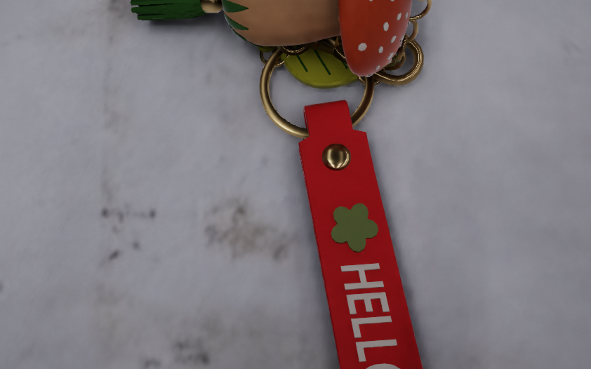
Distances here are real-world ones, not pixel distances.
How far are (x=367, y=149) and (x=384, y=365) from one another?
0.166 feet

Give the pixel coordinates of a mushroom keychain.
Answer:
[313, 27]

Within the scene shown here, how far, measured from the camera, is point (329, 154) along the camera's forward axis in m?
0.157

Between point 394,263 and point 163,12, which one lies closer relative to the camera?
point 394,263

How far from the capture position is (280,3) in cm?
15.2

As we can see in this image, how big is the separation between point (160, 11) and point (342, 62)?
4.9cm

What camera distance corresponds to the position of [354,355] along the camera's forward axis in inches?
5.43

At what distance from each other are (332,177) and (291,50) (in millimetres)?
38

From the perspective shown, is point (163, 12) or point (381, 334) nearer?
point (381, 334)

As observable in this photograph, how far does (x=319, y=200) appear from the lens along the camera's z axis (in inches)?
6.04

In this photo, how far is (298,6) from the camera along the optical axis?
0.497 ft

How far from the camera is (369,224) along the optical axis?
0.150m

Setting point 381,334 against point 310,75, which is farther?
point 310,75

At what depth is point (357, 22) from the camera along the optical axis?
0.461 ft

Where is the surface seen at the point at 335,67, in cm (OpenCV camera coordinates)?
(1.0, -3.0, 16.9)

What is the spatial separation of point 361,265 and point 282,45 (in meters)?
0.060

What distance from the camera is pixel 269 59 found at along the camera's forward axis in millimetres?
170

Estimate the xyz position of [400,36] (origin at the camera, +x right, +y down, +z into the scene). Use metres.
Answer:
(0.025, -0.035, 0.154)
